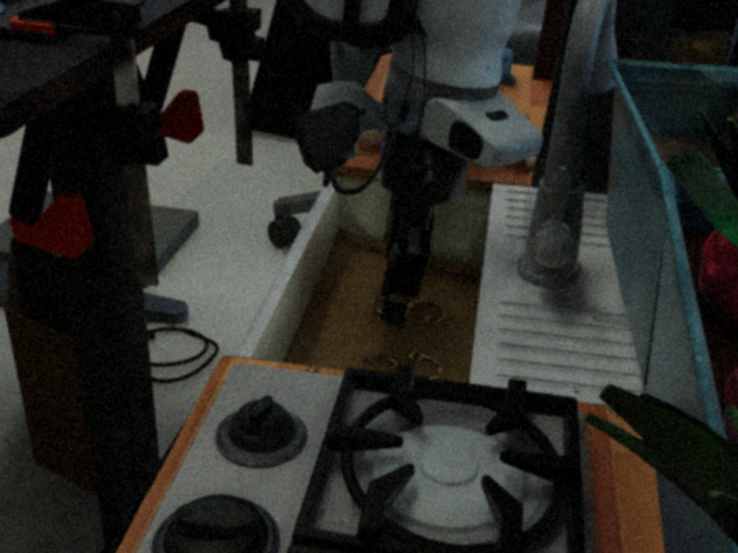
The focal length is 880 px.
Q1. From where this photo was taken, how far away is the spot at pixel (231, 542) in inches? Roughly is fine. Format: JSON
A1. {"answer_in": 16}

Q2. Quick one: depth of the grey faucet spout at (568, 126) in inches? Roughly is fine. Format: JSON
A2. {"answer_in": 24}

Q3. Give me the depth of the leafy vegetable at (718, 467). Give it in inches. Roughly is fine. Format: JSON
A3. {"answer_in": 8}

